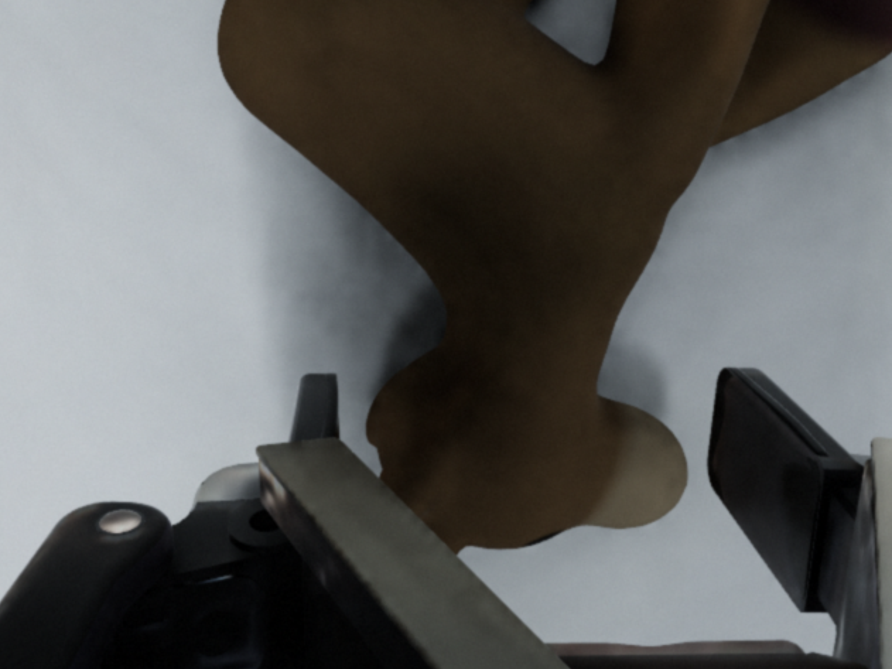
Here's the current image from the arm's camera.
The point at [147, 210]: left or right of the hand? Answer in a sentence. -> Relative to the gripper, the point at [147, 210] is on the left.
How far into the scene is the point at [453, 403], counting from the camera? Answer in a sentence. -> The point at [453, 403] sits 208 mm from the camera.
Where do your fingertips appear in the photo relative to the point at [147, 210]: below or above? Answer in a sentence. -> The fingertips appear below the point at [147, 210] in the photo.
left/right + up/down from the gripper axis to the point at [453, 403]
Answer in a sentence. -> The sideways and vertical offset from the gripper's axis to the point at [453, 403] is 8 mm left and 15 mm down.
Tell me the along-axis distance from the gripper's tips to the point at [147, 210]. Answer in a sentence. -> To be level with the point at [147, 210], the gripper must still advance 79 mm.
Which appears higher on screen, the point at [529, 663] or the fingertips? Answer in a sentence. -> The fingertips are higher in the image.
